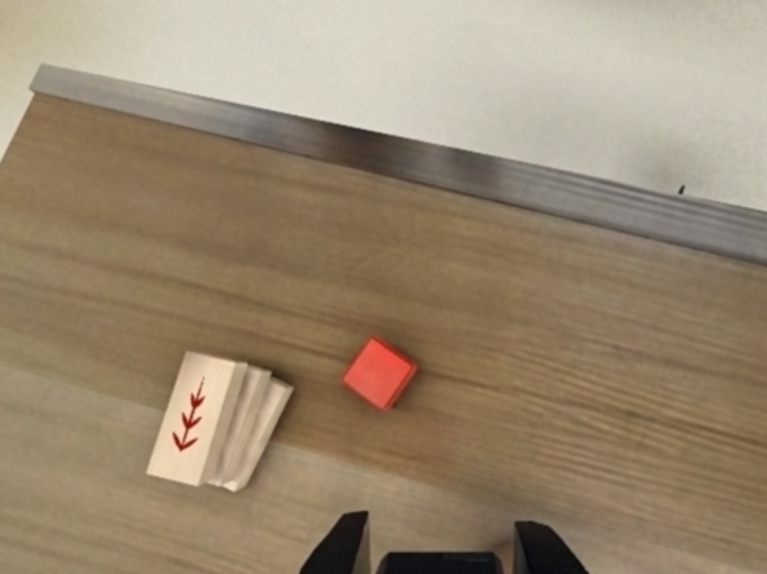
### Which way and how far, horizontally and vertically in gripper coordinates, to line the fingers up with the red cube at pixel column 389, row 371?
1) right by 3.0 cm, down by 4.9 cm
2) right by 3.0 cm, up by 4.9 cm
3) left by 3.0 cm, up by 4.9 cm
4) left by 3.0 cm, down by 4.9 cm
3) left by 3.0 cm, up by 4.9 cm

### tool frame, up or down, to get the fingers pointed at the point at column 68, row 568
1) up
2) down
2) down

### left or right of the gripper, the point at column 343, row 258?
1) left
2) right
1) left

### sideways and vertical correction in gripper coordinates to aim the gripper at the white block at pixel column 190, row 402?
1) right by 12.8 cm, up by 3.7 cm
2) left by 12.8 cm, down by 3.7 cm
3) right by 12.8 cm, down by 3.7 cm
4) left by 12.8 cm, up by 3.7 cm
4) left by 12.8 cm, up by 3.7 cm

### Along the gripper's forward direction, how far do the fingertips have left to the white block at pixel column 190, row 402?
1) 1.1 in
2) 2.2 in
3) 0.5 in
2) 2.2 in

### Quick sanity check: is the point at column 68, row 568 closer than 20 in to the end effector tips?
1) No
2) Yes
2) Yes

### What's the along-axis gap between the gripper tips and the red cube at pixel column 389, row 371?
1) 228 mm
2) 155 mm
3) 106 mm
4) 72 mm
4) 72 mm

